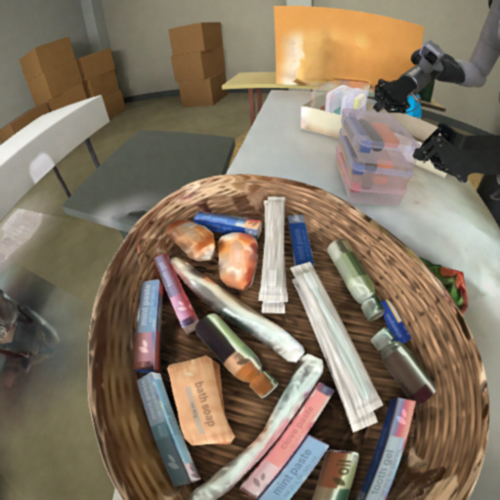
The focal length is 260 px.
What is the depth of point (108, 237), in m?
1.414
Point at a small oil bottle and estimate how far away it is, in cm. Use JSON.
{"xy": [246, 359], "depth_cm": 22.0}
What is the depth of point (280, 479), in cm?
14.7
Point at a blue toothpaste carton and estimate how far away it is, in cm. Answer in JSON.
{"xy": [178, 475], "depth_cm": 15.2}
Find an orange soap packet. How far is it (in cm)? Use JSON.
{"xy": [195, 416], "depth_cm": 17.8}
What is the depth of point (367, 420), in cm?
17.4
